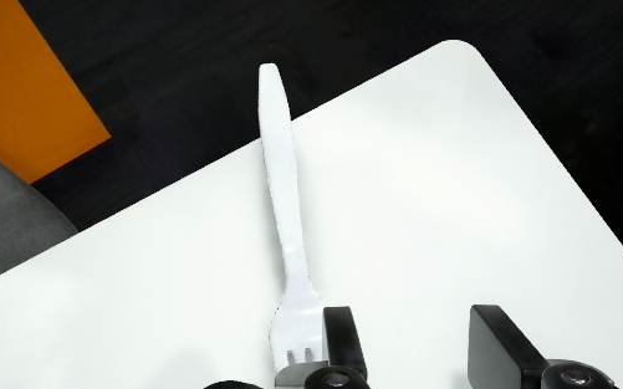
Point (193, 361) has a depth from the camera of 22.5cm.
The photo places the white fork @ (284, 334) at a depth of 22.7cm.
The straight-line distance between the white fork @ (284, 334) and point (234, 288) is 2.6cm.
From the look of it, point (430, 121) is 27.1cm from the camera.
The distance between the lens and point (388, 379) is 22.5cm.
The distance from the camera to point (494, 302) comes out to 23.9cm.
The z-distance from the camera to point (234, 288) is 23.7cm.
